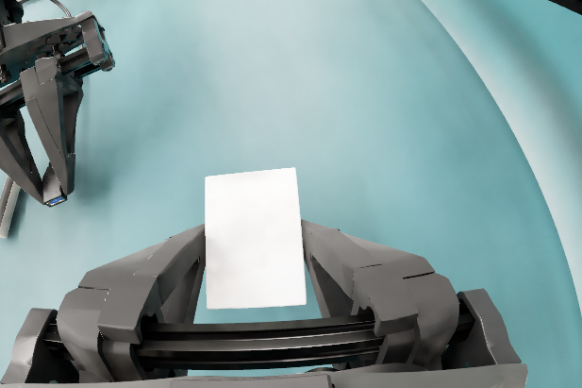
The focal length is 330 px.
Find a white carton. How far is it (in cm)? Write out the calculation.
Position in the image: (240, 253)
Endpoints: (248, 171), (257, 307)
Apparent size = √((257 - 248)² + (307 - 171)²) = 136 px
Real size ≈ 6.4 cm
Depth = focal length × real size / apparent size = 330 × 6.4 / 136 = 15.5 cm
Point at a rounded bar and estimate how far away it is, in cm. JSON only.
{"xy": [1, 220], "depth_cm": 22.9}
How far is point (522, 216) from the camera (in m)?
0.233
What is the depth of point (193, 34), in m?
0.318
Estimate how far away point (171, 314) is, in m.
0.127
